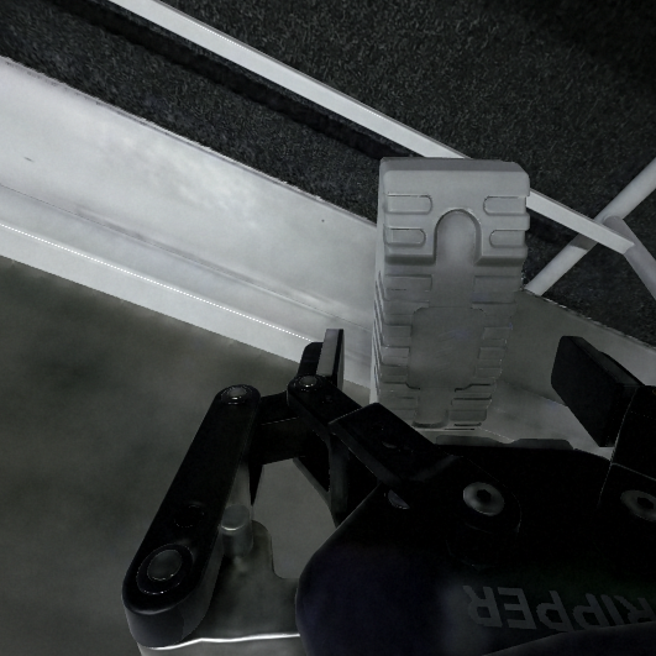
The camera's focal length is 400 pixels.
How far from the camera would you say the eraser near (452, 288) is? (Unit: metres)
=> 0.152
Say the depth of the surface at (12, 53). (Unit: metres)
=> 0.809
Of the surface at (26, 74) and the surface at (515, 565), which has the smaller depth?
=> surface at (515, 565)
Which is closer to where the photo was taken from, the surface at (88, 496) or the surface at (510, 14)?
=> surface at (88, 496)
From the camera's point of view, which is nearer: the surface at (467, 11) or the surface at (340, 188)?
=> surface at (467, 11)
